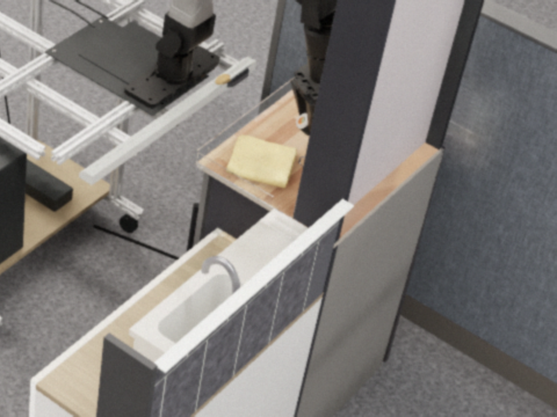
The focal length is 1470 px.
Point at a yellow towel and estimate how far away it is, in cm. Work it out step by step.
Location: (254, 153)
Edges: (233, 153), (292, 169)
Span in the image = √((292 - 233)² + (169 - 153)²) = 61 px
Real span ≈ 10.4 cm
Distance from the camera = focal length · real span / span in the image = 1470 · 10.4 / 61 = 250.6 cm
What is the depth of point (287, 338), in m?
2.42
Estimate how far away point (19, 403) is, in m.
2.83
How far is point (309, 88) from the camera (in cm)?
242.1
